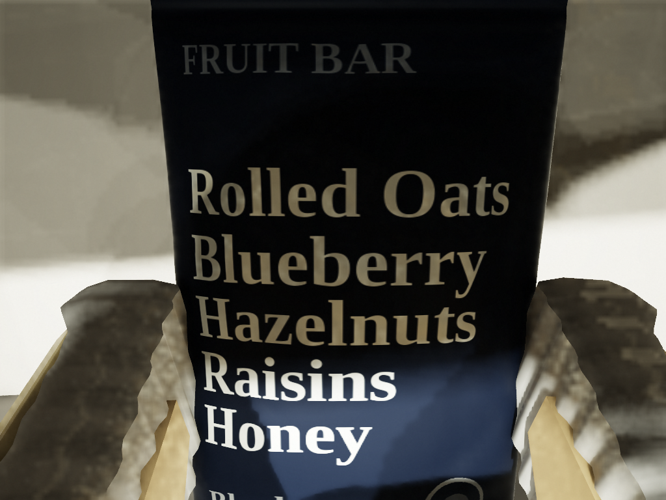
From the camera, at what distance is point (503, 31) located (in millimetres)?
74

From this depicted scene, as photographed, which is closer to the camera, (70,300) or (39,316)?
(70,300)

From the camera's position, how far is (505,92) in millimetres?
74

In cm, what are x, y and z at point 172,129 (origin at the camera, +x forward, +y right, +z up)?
(7.7, -2.4, 1.8)

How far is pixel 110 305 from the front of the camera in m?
0.071

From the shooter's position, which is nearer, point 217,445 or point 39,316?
point 217,445

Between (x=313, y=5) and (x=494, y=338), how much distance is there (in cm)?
5.8

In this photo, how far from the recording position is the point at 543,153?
0.076m

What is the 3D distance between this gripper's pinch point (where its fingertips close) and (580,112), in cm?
16.7

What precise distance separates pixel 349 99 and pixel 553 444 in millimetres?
54

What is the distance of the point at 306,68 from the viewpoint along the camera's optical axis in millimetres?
73

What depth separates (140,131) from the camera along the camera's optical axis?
0.229 metres

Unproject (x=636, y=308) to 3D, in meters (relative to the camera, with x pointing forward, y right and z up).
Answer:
(0.071, 0.042, -0.008)

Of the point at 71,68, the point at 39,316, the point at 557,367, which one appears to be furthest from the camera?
the point at 39,316

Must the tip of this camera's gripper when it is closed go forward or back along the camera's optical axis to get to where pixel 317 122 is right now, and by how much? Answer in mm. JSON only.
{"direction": "back", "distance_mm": 20}

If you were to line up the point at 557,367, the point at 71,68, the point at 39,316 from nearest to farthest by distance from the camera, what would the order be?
the point at 557,367
the point at 71,68
the point at 39,316

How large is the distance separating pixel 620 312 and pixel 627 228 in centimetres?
17.7

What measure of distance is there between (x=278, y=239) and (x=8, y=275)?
240mm

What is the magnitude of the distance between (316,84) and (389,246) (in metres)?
0.025

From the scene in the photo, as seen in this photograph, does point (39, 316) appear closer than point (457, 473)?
No

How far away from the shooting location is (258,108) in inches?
2.86

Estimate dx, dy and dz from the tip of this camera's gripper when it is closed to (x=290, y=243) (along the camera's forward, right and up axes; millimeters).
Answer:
(-17, -10, 14)

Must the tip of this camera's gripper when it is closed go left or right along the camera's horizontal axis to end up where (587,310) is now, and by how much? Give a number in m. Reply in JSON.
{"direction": "right", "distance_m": 0.031}

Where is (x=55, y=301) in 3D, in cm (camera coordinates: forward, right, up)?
(26.0, -14.1, -2.6)

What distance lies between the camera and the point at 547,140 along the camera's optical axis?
76 millimetres

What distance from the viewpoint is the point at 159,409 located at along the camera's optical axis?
0.066m
